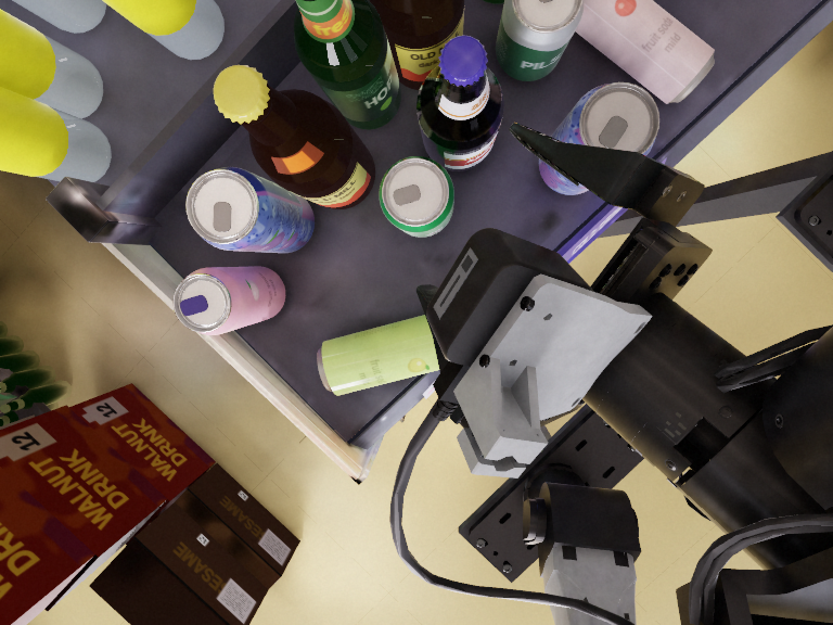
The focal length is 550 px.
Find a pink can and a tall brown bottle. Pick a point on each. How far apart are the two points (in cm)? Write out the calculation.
Pink can: pixel (241, 305), depth: about 46.7 cm
Tall brown bottle: pixel (295, 144), depth: about 36.6 cm
Gap in the image plane: about 12.5 cm
Depth gap = 46.7 - 36.6 = 10.1 cm
Straight-line distance = sqrt(gap in the image plane^2 + depth gap^2) = sqrt(12.5^2 + 10.1^2) = 16.1 cm
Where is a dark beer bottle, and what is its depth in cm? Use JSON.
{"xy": [463, 78], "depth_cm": 34.9}
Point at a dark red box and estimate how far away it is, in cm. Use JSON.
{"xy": [95, 504], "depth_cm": 144.7}
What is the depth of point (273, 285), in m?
0.555
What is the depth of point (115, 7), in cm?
45.4
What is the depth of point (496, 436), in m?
0.166
